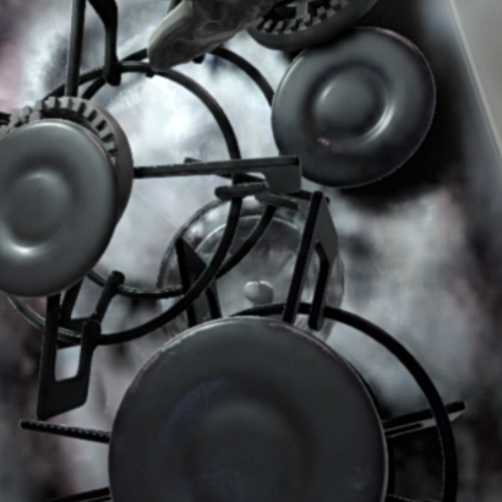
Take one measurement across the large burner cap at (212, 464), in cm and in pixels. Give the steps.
Actual size ≈ 9.9 cm
Edges: (107, 464), (385, 464)
Size in the image = 385 − 107 = 278 px
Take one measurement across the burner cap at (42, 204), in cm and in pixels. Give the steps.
Actual size ≈ 7.5 cm
Edges: (0, 291), (81, 127)
Size in the image = √((81 − 0)² + (291 − 127)²) = 183 px
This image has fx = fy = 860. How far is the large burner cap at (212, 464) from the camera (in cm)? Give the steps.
Depth = focal length × actual size ÷ size in the image = 860 × 9.9 ÷ 278 = 30.6 cm
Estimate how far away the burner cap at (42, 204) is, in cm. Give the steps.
Depth = focal length × actual size ÷ size in the image = 860 × 7.5 ÷ 183 = 35.2 cm
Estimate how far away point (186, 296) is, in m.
0.379
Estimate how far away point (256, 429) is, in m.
0.294
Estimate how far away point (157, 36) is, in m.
0.344
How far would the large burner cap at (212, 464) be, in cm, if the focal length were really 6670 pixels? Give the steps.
Depth = focal length × actual size ÷ size in the image = 6670 × 9.9 ÷ 278 = 237.5 cm
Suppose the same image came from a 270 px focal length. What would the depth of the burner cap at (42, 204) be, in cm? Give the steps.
Depth = focal length × actual size ÷ size in the image = 270 × 7.5 ÷ 183 = 11.1 cm
